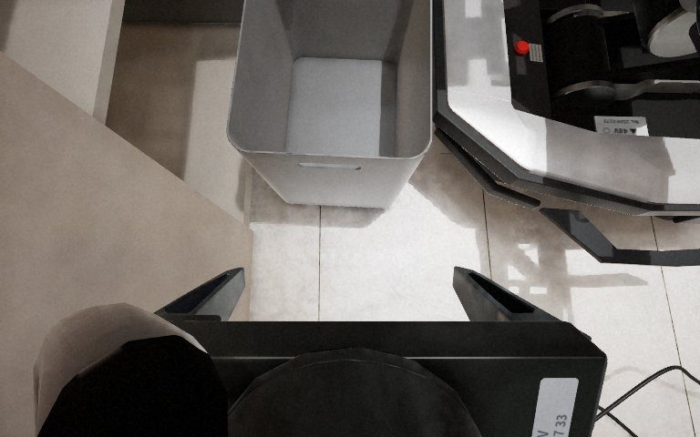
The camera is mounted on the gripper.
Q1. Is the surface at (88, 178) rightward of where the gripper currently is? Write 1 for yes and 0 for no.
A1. 0

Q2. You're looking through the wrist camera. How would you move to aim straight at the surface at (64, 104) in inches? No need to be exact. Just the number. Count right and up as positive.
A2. (-7, +3)

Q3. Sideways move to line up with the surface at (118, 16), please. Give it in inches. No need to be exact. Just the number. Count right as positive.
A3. -8

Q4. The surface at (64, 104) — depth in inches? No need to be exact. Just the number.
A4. 9

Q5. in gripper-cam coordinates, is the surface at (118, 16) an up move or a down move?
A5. up

